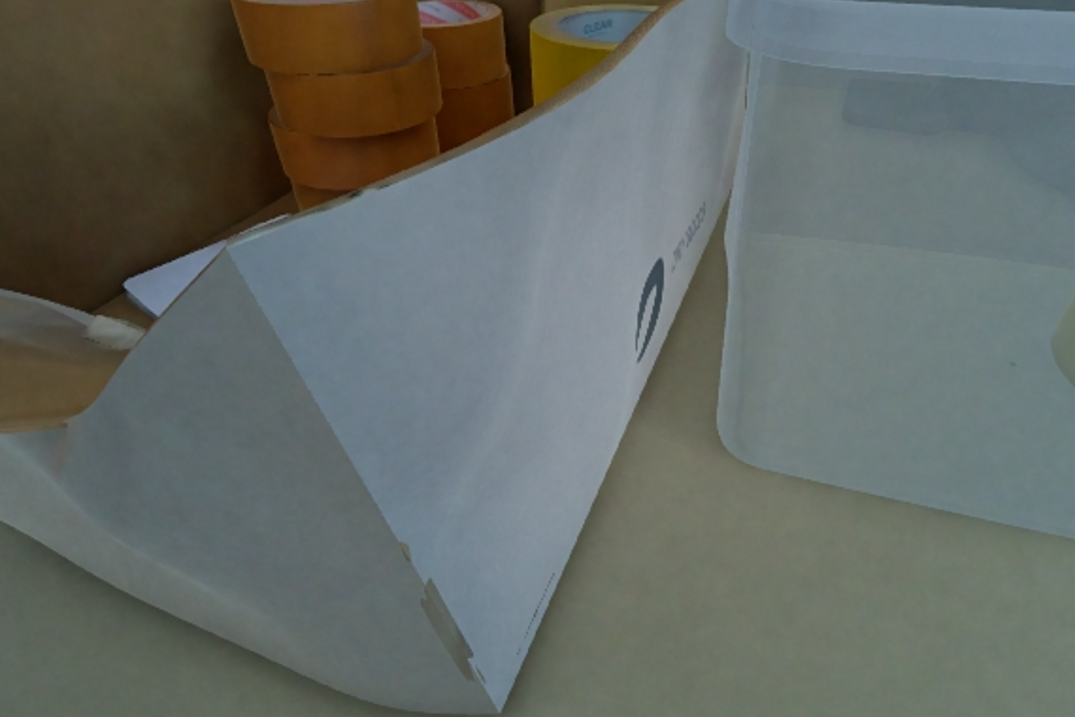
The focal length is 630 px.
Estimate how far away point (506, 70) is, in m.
0.502
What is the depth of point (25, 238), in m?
0.311
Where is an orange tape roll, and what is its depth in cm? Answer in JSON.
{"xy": [334, 31], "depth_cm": 33.9}
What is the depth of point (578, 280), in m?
0.202
